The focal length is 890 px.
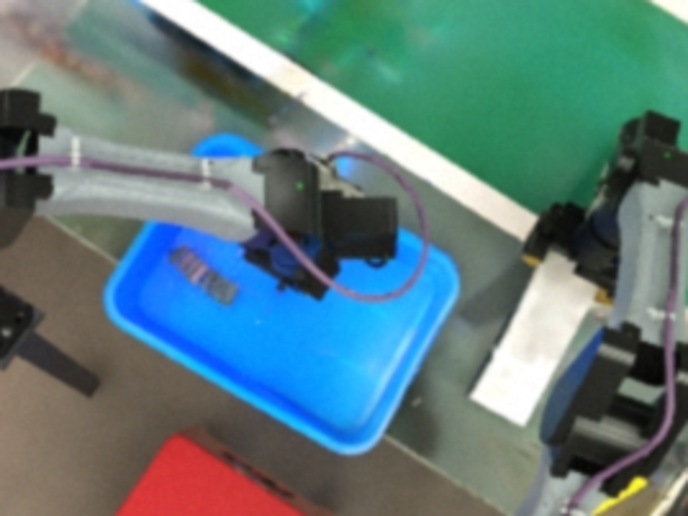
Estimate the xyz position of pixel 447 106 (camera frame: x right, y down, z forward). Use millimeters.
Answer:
(135, -196, 1164)

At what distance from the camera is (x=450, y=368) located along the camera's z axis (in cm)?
106.5

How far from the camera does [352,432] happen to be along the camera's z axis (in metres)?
1.02

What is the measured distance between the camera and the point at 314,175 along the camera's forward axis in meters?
0.77

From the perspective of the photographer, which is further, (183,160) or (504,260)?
(504,260)

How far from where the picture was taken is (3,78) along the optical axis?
112.6 centimetres

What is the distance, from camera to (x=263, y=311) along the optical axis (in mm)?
1064

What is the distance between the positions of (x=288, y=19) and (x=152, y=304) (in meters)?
0.42

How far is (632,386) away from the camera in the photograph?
1.07 m

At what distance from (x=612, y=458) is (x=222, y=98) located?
0.67 m

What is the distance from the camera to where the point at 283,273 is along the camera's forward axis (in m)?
0.91

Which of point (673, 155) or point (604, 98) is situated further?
point (604, 98)

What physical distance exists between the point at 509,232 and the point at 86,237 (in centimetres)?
52.1

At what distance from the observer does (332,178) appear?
0.95 metres

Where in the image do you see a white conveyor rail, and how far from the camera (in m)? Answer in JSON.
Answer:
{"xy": [463, 193], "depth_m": 1.126}

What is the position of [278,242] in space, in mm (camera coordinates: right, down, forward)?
(-55, -12, 749)

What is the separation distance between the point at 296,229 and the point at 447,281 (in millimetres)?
361
